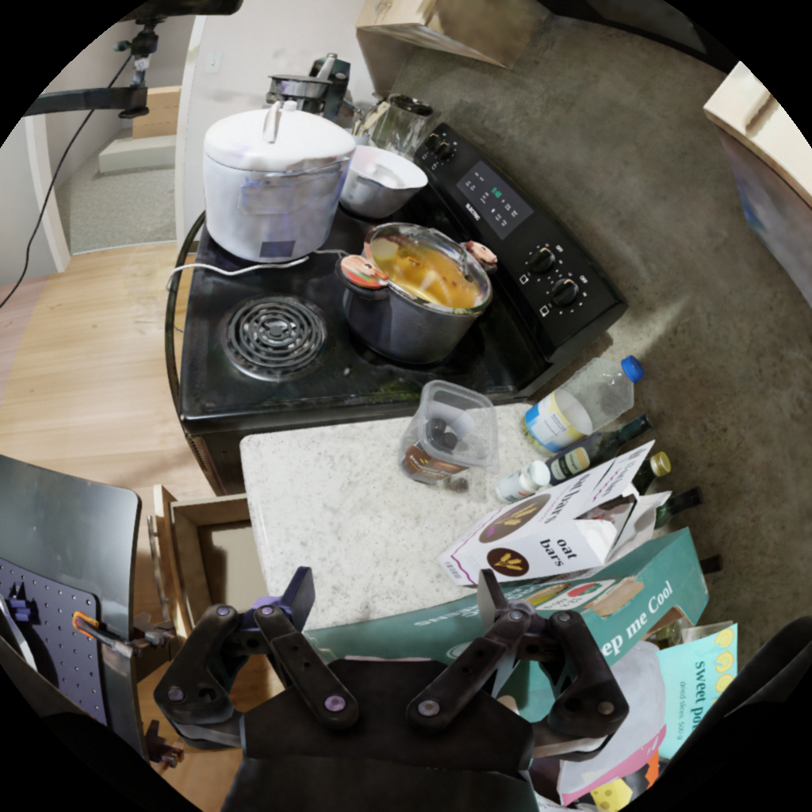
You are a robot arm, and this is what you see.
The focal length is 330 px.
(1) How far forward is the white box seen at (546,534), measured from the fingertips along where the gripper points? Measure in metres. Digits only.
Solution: 0.106
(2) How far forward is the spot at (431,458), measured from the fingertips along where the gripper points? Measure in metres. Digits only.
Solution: 0.252
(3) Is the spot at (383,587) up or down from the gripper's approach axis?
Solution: down
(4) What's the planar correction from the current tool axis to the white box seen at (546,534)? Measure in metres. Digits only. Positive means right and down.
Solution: [+0.136, +0.036]
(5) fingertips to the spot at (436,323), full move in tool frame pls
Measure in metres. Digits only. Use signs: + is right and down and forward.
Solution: [+0.049, -0.187, +0.302]
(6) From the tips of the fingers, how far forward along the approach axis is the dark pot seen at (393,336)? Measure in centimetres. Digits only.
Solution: 33.1
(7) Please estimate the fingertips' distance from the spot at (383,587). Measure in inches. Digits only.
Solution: 11.3
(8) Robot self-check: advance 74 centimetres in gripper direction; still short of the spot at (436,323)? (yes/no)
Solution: no
